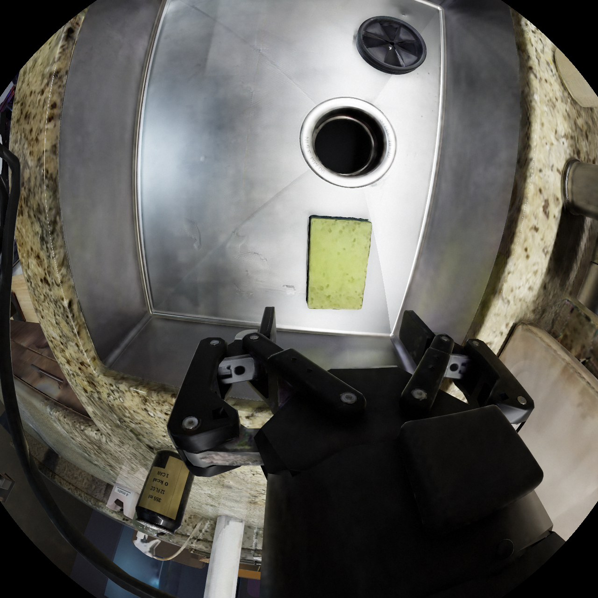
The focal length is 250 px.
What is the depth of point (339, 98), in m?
0.221
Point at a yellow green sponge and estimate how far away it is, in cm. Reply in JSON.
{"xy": [348, 253], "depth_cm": 28.8}
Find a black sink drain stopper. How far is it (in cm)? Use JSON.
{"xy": [377, 43], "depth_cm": 17.0}
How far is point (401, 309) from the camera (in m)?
0.338
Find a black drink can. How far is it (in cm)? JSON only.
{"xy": [166, 504], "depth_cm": 20.0}
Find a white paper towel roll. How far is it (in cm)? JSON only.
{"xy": [226, 529], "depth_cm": 43.2}
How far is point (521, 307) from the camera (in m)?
0.161
